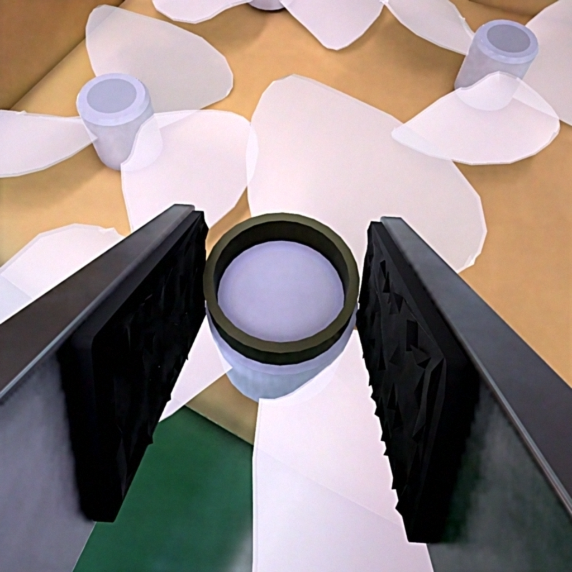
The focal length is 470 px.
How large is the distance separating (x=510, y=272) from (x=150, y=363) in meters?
0.183

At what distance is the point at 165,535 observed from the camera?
0.529 feet

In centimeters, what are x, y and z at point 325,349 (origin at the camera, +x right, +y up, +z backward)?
(0.7, -1.2, -8.6)

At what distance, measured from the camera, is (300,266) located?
0.314ft

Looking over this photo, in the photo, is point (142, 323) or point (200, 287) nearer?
point (142, 323)

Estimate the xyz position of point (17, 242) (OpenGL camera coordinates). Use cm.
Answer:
(-11.3, 1.8, -19.8)

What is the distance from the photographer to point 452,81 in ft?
0.841

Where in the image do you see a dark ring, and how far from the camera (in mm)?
[278, 354], 81 mm

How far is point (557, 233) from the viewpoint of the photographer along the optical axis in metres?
0.212

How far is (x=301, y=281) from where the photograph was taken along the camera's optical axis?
3.71 inches

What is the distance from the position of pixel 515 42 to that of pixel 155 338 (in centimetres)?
23.8

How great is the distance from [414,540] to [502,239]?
18.6 centimetres

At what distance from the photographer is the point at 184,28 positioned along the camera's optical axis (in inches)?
10.54

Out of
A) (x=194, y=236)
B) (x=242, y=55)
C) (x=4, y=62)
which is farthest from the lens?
(x=242, y=55)

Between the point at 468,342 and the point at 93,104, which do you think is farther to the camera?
the point at 93,104

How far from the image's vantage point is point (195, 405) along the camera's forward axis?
17.0cm

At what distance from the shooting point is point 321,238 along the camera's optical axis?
0.302 ft

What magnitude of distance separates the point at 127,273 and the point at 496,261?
0.185 meters
